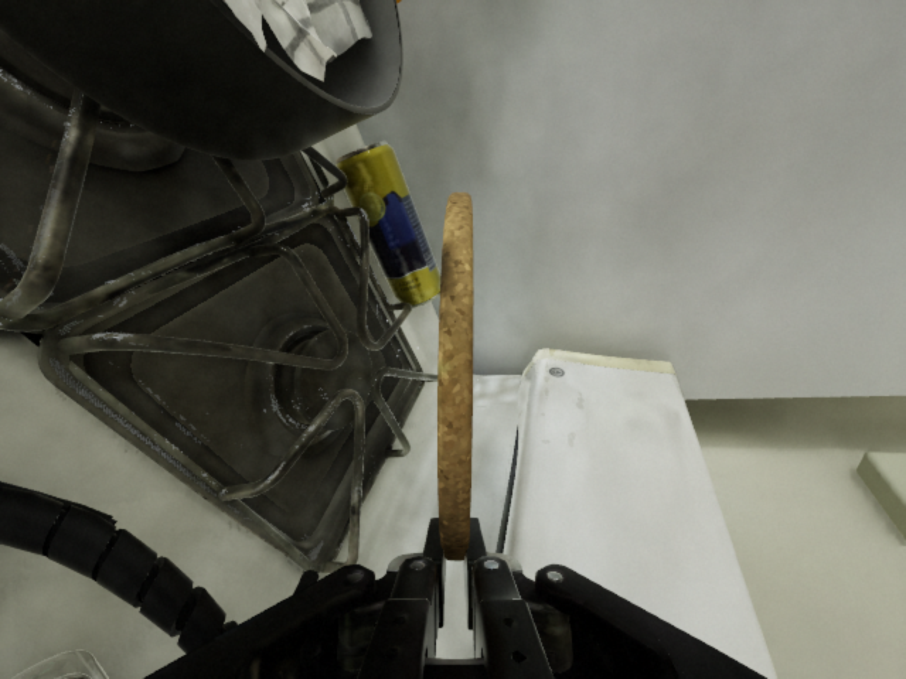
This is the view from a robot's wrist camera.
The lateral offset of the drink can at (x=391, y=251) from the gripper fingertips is 5.9 cm left.
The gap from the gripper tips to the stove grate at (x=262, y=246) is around 20.3 cm.
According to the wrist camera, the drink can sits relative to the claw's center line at 19.5 cm up.
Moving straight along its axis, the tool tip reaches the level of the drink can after 13.5 cm.
